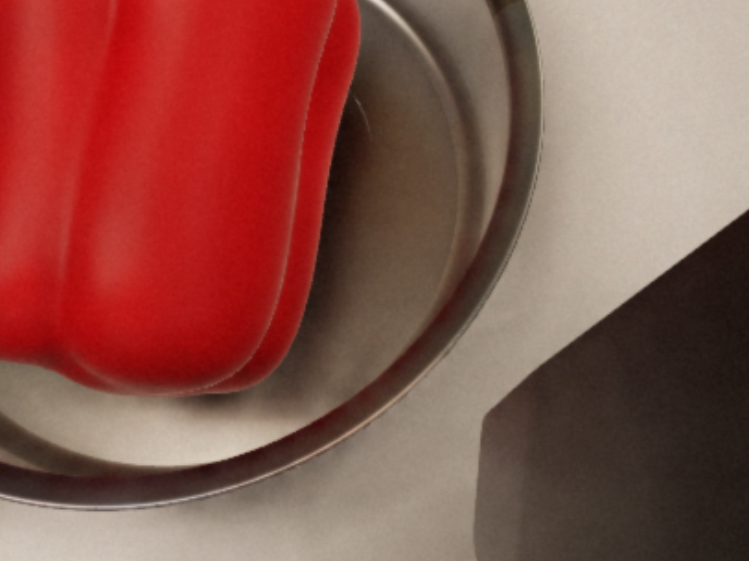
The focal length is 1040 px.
- State the lateral offset of point (x=488, y=91) with respect to the gripper tips.
- Roughly 3 cm right for point (x=488, y=91).
- Report point (x=488, y=91)'s offset above or below the gripper's aim line in the tool frame.
- Nudge it 1 cm up.
- How far is point (x=207, y=271) from where the fingertips are?
- Distance is 3 cm.
- Distance from the jaw tips to point (x=488, y=91) along the approach axis?
- Approximately 7 cm.
